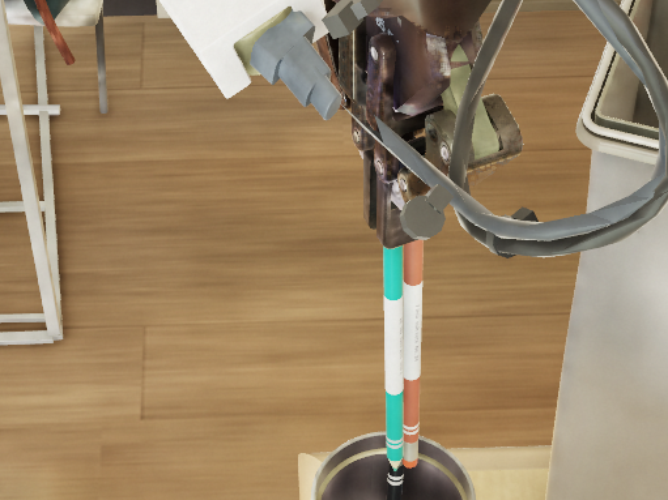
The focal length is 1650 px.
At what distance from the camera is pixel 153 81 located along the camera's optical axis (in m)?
2.437

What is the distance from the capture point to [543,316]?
2.139 meters

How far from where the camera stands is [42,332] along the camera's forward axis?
209.7cm

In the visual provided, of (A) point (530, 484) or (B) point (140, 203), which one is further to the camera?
(B) point (140, 203)

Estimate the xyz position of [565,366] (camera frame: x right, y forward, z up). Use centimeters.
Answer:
(11.9, 85.1, -6.0)

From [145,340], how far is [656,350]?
134.7 centimetres

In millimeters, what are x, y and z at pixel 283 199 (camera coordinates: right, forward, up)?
(-70, 2276, 70)

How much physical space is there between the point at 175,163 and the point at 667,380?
155.1 centimetres

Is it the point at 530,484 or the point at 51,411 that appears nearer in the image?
the point at 530,484

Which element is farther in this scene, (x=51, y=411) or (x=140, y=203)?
(x=140, y=203)

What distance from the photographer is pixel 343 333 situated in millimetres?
2114

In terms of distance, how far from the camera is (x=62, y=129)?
7.756 ft

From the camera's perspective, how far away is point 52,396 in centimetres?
203.8

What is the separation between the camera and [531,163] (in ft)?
7.642

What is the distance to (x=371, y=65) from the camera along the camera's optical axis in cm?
57.0

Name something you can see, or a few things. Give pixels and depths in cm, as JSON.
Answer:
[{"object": "teal pencil", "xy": [394, 367], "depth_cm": 70.5}]

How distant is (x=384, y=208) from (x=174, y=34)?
6.323ft

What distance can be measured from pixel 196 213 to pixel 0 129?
334 millimetres
